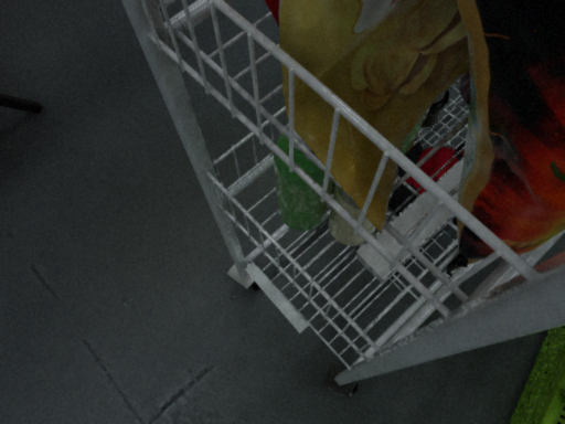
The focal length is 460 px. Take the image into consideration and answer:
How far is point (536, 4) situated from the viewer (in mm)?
114

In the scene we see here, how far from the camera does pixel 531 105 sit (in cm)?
13.8

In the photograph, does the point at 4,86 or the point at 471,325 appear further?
the point at 4,86

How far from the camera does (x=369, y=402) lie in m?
0.803

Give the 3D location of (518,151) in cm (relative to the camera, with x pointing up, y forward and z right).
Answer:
(2.0, 15.5, 8.0)

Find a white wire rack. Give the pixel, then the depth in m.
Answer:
[502,301], 0.152 m

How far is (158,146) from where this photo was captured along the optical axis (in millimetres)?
1004

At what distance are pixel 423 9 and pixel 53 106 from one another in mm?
1027

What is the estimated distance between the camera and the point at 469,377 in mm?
816

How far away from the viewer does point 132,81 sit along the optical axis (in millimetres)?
1070

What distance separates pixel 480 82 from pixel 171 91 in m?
0.234

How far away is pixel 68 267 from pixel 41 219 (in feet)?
0.421

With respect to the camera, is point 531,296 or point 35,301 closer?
point 531,296

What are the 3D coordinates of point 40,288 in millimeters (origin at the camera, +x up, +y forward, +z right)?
(-150, 889, -472)

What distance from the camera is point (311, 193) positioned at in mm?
428

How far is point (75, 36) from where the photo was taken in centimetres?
112.3

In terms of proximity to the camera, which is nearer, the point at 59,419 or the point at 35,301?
the point at 59,419

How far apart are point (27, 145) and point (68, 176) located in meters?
0.132
